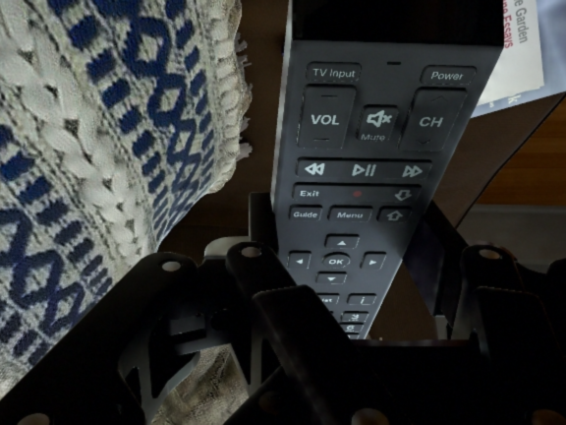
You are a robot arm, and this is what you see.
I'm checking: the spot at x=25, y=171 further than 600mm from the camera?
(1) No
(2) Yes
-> 1
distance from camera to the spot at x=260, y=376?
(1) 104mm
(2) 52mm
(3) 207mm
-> 1
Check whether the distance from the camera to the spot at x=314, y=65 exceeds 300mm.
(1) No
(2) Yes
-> 1
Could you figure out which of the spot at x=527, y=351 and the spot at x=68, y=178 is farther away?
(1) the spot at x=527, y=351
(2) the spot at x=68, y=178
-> 2
